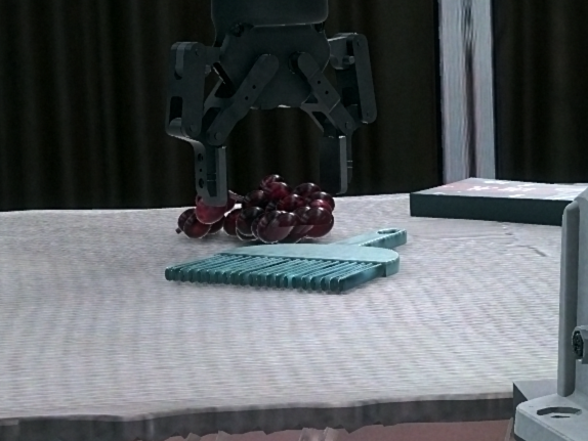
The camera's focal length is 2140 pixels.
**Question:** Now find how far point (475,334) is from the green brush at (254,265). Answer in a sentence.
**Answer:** The vector from the green brush at (254,265) to point (475,334) has a length of 0.7 ft.

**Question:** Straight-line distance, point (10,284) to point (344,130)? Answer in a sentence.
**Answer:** The 3D distance between point (10,284) and point (344,130) comes to 0.9 ft.

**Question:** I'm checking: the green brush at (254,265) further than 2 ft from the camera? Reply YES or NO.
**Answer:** YES

